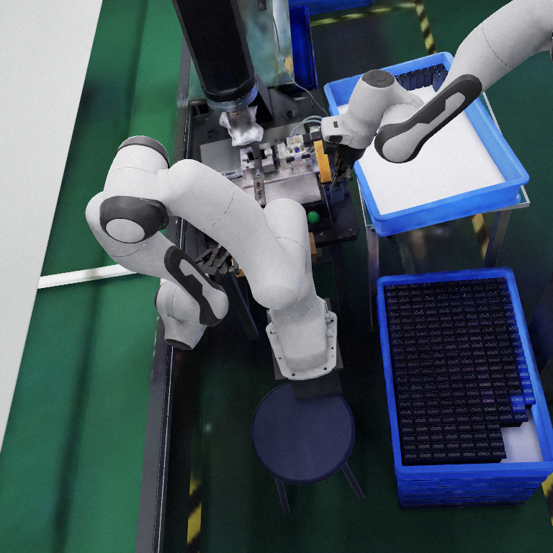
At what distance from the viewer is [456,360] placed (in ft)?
5.399

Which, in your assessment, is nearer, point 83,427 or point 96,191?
point 83,427

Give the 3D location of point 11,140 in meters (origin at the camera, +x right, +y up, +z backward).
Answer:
(-0.558, 0.288, -1.193)

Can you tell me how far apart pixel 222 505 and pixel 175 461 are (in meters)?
0.256

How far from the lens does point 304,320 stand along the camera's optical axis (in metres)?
1.344

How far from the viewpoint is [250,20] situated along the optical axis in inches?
89.25

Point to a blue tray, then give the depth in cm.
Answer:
(528, 447), 155.3 cm

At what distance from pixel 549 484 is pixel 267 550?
98.1 centimetres

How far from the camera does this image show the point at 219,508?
2.048 m

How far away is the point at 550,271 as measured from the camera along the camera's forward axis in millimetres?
2324

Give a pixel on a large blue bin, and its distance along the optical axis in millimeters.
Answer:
[470, 204], 1531 millimeters

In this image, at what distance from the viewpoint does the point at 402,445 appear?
1.558 m

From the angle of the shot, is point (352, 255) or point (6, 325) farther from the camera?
point (352, 255)

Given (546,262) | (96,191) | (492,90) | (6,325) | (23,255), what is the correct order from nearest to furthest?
(6,325) → (23,255) → (96,191) → (546,262) → (492,90)

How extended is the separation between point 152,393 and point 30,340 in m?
0.439

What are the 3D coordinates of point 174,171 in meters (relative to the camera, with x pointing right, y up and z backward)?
(-0.182, 0.187, -1.008)

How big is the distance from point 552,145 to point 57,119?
90.89 inches

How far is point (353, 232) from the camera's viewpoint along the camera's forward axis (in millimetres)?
1721

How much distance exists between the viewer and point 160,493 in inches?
53.32
